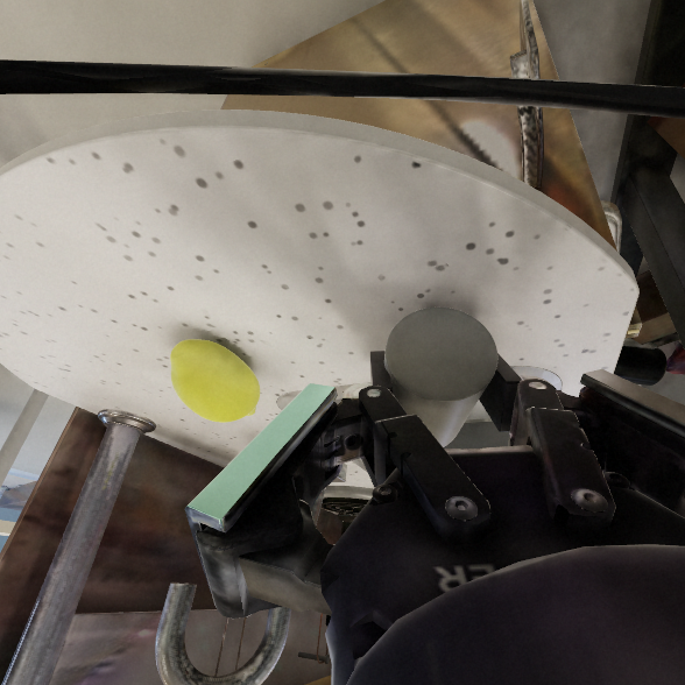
farther from camera (the yellow toy lemon @ 218,400 vs the surface at 402,640) = The yellow toy lemon @ 218,400
farther from camera (the surface at 149,424 vs the surface at 500,524) = The surface at 149,424
farther from camera (the surface at 438,105 vs the surface at 71,11) = The surface at 71,11
farther from camera (the surface at 637,111 vs the surface at 303,431) = The surface at 303,431
distance from the surface at 71,11 to the yellow toy lemon @ 218,400 = 70.5 centimetres
spatial distance the surface at 303,431 to the surface at 438,105 = 35.0 centimetres
line length the surface at 149,424 to the surface at 637,111 = 35.9 centimetres
